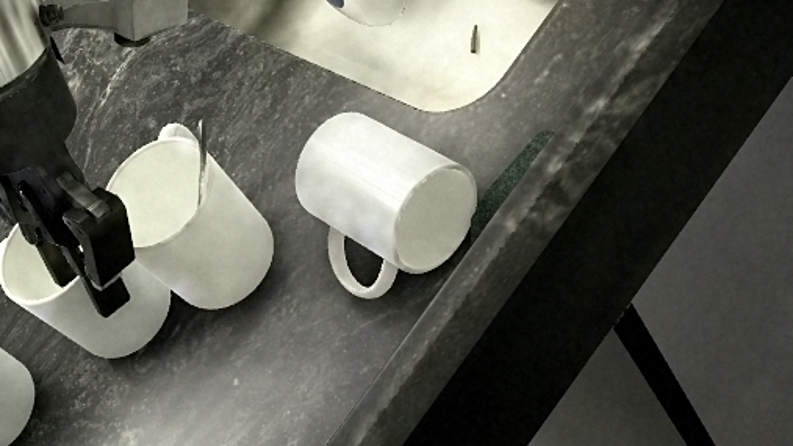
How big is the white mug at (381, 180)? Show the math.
Physical size ≈ 10.5 cm
Edge pixels: (348, 112), (426, 270)
Size in the image = √((426 − 348)² + (270 − 112)²) = 176 px
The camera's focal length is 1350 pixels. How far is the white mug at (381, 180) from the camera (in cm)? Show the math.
Distance = focal length × physical size ÷ size in the image = 1350 × 10.5 ÷ 176 = 80.5 cm
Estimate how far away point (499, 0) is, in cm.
105.7
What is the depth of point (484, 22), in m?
1.055
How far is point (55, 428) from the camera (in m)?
0.892
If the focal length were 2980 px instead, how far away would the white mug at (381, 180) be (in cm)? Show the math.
Distance = focal length × physical size ÷ size in the image = 2980 × 10.5 ÷ 176 = 177.8 cm
